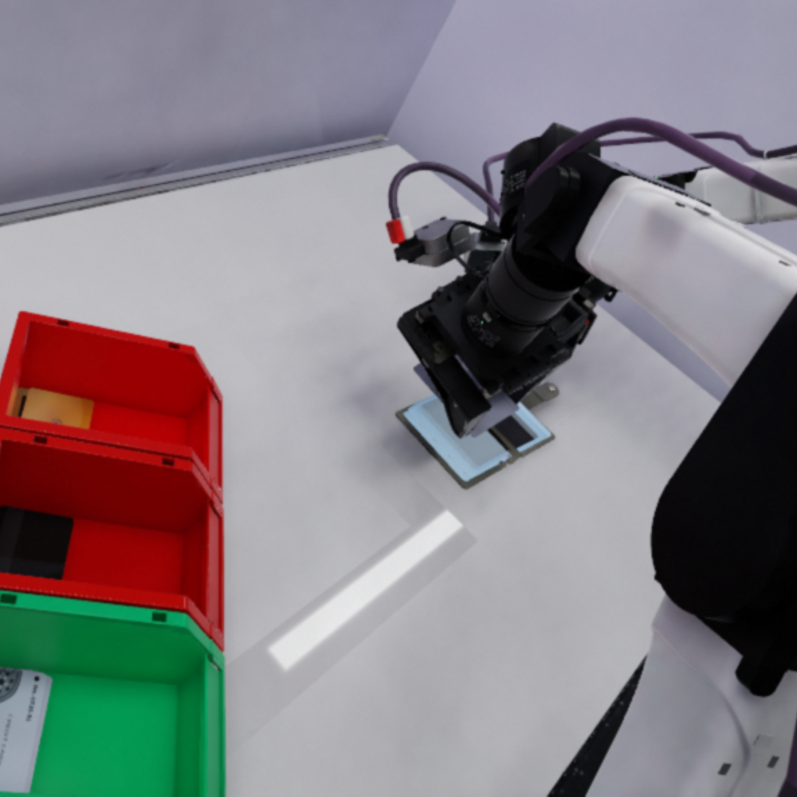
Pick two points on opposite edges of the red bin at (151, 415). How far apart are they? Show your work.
Actual size ~ 18.3 cm
Edges: (5, 358), (222, 430)
Size in the image = sqrt((222 - 5)**2 + (430 - 358)**2) = 229 px
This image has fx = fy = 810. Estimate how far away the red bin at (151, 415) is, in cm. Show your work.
Distance = focal length * actual size / size in the image = 810 * 18.3 / 229 = 64.7 cm
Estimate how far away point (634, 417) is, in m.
0.968
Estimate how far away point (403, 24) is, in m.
1.125
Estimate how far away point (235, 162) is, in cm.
109.4
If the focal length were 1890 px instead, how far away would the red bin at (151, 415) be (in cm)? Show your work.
Distance = focal length * actual size / size in the image = 1890 * 18.3 / 229 = 151.0 cm
